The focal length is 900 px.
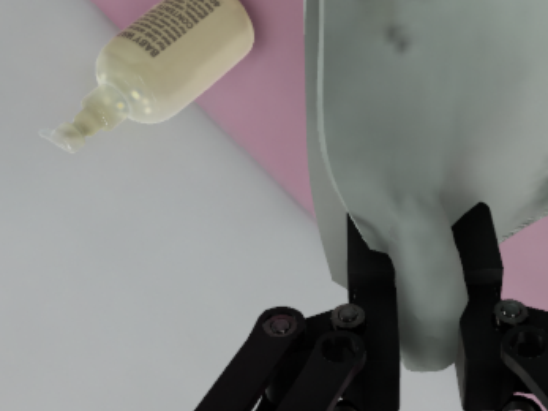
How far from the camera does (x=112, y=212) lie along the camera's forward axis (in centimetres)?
82.9

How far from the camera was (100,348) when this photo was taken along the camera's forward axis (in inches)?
31.16

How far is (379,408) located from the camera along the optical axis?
0.456 feet

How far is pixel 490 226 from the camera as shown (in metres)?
0.149

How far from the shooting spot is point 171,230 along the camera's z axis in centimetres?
83.7

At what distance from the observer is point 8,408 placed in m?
0.761

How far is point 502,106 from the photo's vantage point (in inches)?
5.77

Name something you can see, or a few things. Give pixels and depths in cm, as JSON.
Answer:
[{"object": "cream pump bottle", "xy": [171, 52], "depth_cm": 66.2}]

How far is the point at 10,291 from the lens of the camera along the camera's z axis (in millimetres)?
788
